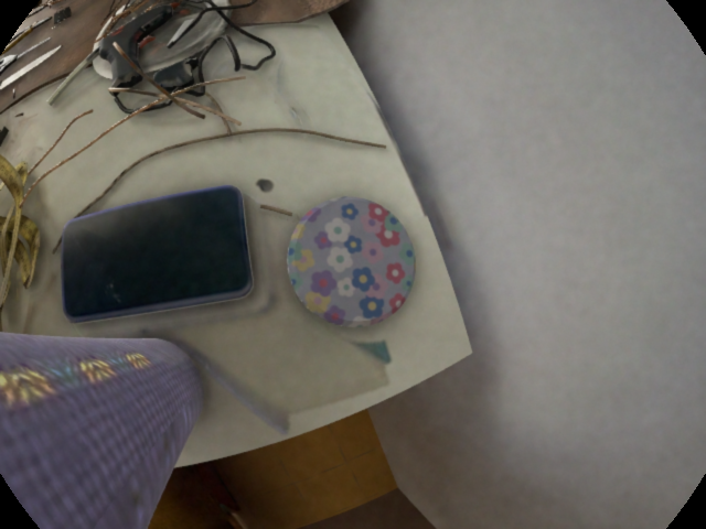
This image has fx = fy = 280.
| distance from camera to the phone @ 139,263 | 155 mm |
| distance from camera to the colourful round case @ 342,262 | 188 mm |
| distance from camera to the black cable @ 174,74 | 173 mm |
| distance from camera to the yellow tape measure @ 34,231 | 128 mm |
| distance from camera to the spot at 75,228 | 141 mm |
